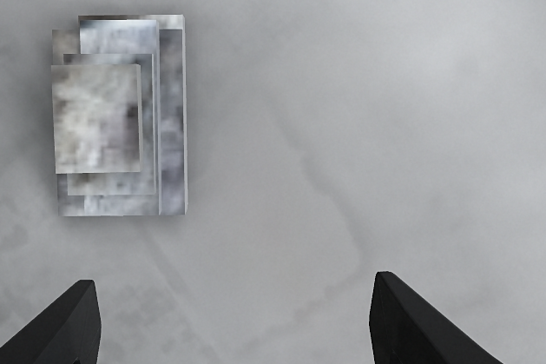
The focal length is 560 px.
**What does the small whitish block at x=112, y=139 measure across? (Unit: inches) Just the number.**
1.2

